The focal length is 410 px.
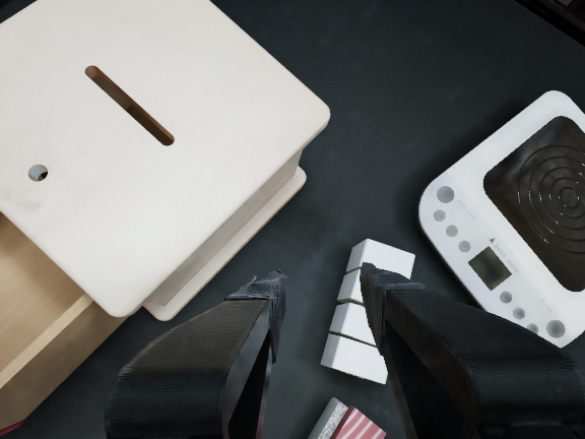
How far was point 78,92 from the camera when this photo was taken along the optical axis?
205 mm

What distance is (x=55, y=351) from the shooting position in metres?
0.204

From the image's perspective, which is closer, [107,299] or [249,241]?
[107,299]

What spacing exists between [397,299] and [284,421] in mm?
214

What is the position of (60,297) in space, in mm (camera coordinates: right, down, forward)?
(-148, 50, 268)

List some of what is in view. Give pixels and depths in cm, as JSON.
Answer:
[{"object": "white sushi roll block", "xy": [347, 357], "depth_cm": 25.8}, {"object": "white kitchen appliance", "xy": [529, 248], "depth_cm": 29.8}]

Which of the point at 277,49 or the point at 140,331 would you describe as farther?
the point at 277,49

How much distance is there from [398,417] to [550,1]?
405mm

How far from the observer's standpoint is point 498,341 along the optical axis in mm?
75

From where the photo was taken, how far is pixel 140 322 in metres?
0.285

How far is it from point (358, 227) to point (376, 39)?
0.179 meters

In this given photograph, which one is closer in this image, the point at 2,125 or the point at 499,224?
the point at 2,125

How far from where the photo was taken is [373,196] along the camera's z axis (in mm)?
329

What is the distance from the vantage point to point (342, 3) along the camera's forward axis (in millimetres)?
374

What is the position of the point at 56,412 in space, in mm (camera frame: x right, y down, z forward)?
(-150, 123, 267)

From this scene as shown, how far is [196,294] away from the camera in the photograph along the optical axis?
0.292 meters

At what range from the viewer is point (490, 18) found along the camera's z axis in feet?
1.284

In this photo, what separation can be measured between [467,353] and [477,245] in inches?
9.93
